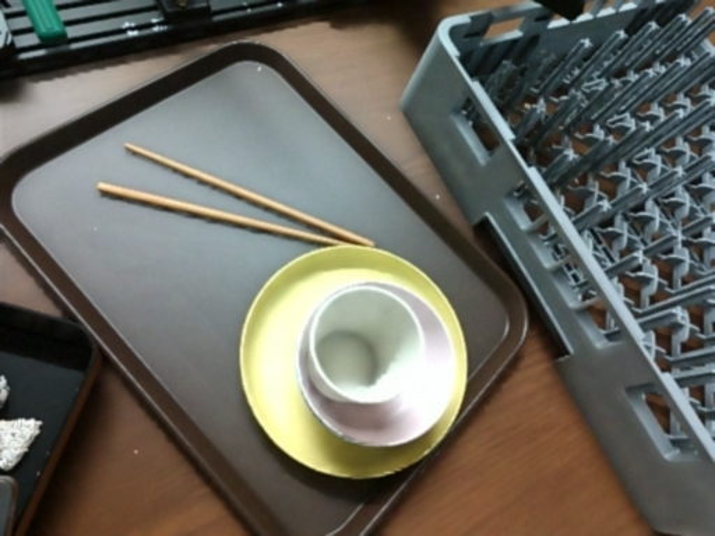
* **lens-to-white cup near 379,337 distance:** 370 mm
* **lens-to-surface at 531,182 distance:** 395 mm
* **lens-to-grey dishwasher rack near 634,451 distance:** 399 mm
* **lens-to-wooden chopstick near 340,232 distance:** 434 mm
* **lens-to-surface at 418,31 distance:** 570 mm
